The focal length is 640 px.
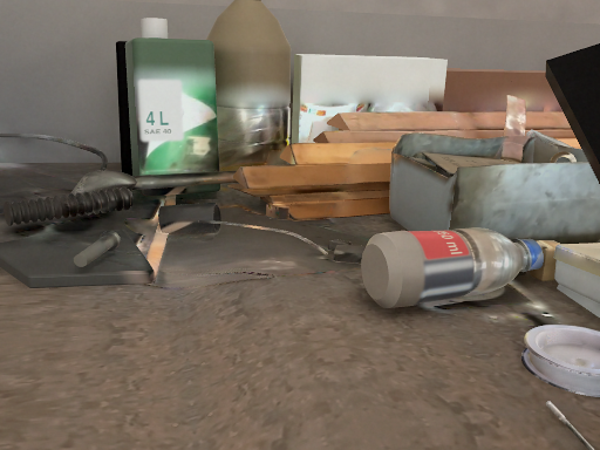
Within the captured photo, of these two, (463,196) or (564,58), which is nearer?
(564,58)

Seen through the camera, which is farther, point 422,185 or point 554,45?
point 554,45

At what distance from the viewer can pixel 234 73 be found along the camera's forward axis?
0.912 meters

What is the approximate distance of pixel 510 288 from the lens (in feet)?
1.972

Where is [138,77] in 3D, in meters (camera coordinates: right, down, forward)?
(-0.206, -0.188, 0.817)

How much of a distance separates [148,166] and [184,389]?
431 millimetres

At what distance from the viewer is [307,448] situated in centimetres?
37.3

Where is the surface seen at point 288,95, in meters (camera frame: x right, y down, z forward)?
(-0.017, -0.196, 0.969)

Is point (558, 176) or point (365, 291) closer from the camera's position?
point (365, 291)

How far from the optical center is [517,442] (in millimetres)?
371

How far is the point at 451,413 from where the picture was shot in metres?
0.397

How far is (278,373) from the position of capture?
455mm

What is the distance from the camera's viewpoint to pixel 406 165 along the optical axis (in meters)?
0.755

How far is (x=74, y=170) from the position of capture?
102.0 centimetres

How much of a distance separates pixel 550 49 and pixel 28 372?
107.8 cm

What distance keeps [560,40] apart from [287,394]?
103.0 cm

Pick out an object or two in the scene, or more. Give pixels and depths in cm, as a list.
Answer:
- plastic bottle [455, 254]: 53.7 cm
- green oil can [171, 84]: 83.2 cm
- white spool [550, 348]: 47.4 cm
- thin metal rod [564, 420]: 38.9 cm

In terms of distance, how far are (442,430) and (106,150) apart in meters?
0.854
